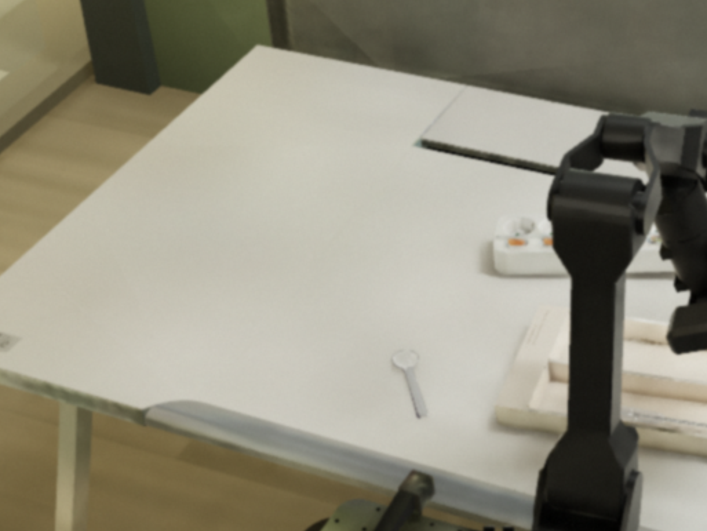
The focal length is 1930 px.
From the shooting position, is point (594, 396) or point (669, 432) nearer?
point (594, 396)

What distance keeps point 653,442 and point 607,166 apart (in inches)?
21.42

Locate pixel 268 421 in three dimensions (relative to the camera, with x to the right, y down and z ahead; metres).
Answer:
(-0.091, 0.167, 2.098)

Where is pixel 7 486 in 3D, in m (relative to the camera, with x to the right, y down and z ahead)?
(-0.552, 0.352, 3.157)

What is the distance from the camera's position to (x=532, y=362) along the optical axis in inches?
82.34

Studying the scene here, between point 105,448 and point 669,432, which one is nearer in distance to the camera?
point 669,432

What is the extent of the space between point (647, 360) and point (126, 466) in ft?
4.183

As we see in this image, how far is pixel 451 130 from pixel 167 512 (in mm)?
876

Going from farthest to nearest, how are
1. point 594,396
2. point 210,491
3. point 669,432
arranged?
point 210,491 → point 669,432 → point 594,396

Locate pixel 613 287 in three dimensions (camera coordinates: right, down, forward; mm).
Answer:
(215, 18, 1586)

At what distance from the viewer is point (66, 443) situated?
2.486 metres

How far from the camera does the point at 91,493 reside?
3123 millimetres

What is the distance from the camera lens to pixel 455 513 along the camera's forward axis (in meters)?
1.982

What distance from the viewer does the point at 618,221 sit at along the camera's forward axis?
1.546 metres

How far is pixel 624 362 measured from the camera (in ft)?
6.946

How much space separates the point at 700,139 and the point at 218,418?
64.7 cm

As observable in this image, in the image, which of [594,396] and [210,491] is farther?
[210,491]

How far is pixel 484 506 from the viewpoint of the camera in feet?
6.458

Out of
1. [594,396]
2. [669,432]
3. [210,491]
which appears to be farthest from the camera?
[210,491]

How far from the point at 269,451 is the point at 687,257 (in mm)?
512

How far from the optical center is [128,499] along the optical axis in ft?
10.172

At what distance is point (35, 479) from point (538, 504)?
5.334 feet

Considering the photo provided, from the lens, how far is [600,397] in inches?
64.32
